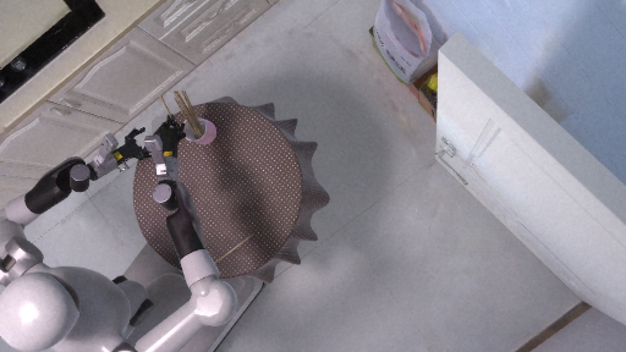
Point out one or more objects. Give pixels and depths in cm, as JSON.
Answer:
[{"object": "rice bag", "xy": [397, 21], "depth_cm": 262.5}]

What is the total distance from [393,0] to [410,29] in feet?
0.419

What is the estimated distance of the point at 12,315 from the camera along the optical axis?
65.99 inches

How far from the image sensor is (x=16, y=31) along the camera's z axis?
2.388 metres

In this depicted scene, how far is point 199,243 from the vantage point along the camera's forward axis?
2.007m

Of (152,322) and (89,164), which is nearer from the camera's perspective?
(89,164)

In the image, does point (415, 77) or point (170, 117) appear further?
point (415, 77)

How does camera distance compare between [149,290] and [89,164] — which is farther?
[149,290]

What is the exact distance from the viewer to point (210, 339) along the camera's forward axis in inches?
113.54

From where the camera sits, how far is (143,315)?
2.373 m

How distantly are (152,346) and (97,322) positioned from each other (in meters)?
0.162

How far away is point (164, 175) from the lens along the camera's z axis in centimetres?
206.1

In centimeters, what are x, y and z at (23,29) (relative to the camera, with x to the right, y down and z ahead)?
(-96.3, -48.7, 238.3)

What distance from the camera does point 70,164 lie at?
2162 millimetres

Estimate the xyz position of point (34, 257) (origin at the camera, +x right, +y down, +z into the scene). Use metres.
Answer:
(-0.785, 0.229, 2.018)

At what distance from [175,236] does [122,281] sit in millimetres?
477

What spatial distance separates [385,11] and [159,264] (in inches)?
53.33

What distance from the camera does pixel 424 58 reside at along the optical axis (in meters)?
2.554
